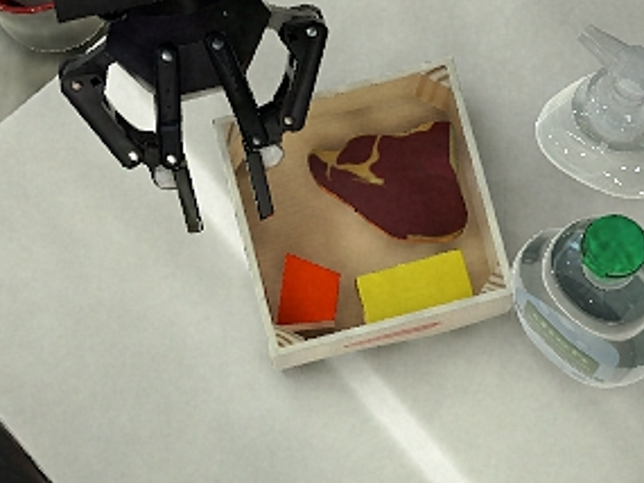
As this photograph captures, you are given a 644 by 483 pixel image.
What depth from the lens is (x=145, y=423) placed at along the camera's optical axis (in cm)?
144.8

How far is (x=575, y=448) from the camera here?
1.44 metres

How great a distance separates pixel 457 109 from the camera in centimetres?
141.3

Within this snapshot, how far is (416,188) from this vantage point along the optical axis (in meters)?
1.45

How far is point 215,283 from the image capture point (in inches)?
57.48

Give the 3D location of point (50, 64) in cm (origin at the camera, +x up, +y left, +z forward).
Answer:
(11.1, 16.9, 165.5)

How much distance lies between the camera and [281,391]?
1450mm

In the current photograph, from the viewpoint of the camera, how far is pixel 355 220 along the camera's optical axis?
57.45 inches

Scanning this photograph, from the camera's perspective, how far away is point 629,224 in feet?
4.04

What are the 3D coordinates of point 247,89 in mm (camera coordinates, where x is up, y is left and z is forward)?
(75, 37, 1312)

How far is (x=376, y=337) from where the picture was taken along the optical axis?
4.643 feet
